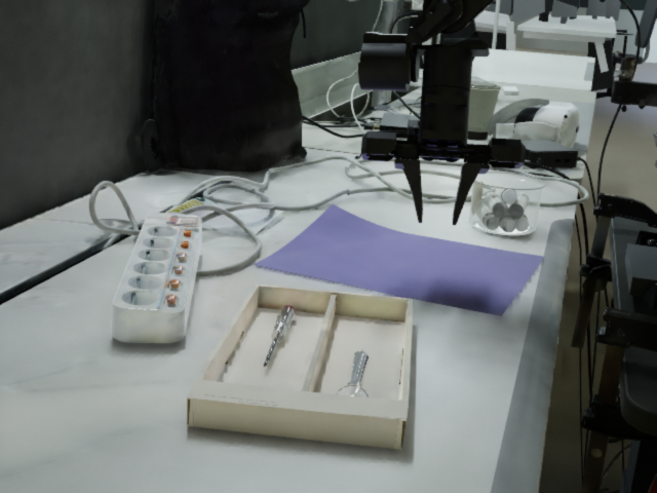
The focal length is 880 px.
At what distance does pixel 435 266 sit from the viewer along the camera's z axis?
1168 mm

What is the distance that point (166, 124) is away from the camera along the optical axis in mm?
1579

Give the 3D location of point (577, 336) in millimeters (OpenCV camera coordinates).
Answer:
(382, 138, 1358)

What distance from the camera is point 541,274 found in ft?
3.831

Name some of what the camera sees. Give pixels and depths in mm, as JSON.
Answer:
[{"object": "white cables", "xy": [377, 175], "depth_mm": 1529}, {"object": "white power strip", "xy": [147, 318], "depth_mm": 869}, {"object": "clear tub", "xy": [485, 189], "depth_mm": 1324}, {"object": "clear plastic spoon", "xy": [358, 365], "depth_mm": 845}, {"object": "black bag", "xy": [238, 77], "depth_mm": 1566}, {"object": "purple flat sheet", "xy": [493, 283], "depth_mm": 1115}]

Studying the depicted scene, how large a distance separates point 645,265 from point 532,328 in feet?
0.551

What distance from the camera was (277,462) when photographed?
2.256ft

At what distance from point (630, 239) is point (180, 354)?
71.5cm

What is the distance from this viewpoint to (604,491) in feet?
6.555

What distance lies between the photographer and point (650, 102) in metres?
1.257

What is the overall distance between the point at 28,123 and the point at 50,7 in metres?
0.172

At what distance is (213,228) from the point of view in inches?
49.97

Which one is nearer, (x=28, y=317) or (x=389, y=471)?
(x=389, y=471)

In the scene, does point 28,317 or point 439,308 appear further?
point 439,308

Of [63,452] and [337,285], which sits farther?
[337,285]

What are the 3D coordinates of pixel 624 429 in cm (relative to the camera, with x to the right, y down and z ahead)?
(29.9, 18.5, 89.2)

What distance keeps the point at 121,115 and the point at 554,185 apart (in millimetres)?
810

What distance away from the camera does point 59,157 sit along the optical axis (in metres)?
1.351
